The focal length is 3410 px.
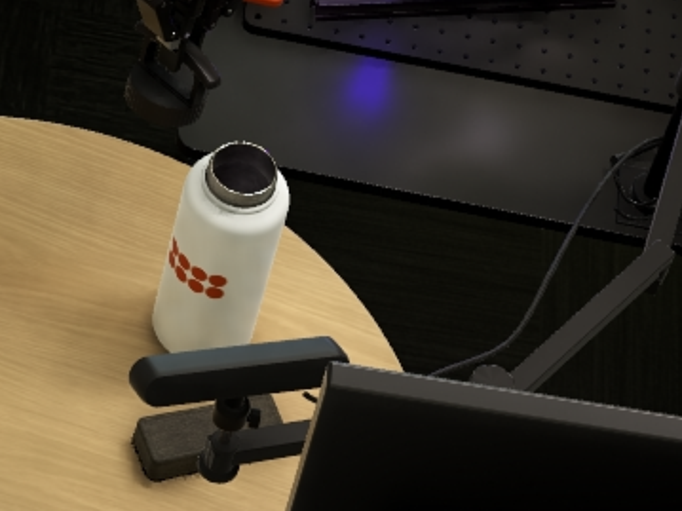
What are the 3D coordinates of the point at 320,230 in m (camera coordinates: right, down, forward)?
(-0.025, -0.029, 4.020)

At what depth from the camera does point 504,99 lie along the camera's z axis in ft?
10.701

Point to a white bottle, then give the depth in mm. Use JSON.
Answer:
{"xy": [232, 278], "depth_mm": 2915}

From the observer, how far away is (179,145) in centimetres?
316.3

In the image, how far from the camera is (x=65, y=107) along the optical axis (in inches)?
159.82

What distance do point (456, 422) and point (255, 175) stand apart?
109.0 cm

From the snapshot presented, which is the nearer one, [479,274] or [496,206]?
[496,206]

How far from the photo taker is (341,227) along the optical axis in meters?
4.030

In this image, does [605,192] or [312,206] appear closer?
[605,192]

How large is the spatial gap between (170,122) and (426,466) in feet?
3.303

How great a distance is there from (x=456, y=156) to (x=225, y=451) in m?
0.632

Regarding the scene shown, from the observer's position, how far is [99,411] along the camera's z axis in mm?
2972

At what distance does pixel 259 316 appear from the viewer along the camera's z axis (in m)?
3.066

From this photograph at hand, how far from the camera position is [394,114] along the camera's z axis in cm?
322.4

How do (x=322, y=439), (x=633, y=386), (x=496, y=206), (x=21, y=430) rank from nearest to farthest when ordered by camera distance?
(x=322, y=439) → (x=21, y=430) → (x=496, y=206) → (x=633, y=386)

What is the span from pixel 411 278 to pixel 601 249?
24.5 cm

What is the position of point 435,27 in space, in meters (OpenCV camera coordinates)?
(0.091, -0.219, 3.282)

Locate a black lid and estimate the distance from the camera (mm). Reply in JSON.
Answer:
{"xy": [154, 92], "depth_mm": 2852}

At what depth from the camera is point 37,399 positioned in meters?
2.967
